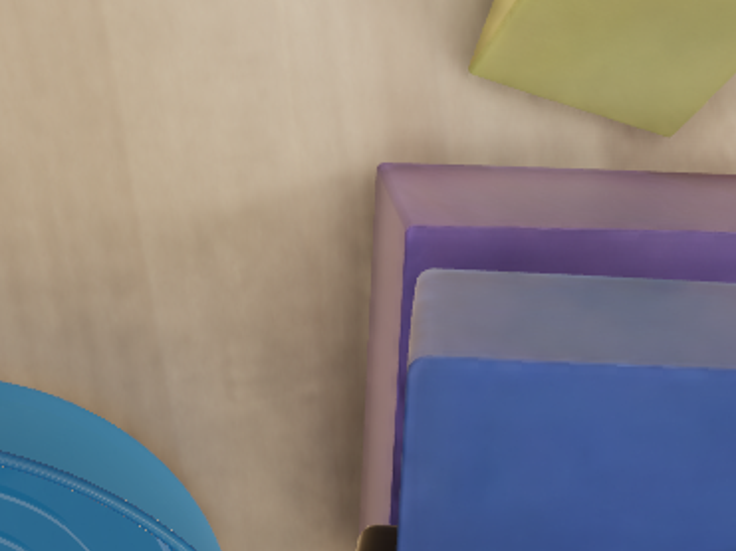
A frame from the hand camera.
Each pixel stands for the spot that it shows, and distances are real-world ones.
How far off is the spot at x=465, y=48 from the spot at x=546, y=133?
~2.0 cm.
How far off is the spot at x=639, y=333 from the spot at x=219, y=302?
~10.3 cm.
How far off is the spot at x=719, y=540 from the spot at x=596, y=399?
~1.9 cm.
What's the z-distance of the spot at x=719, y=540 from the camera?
~13.0 cm.
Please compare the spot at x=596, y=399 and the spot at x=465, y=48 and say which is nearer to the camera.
The spot at x=596, y=399.
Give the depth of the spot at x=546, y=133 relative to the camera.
~22.1 cm.
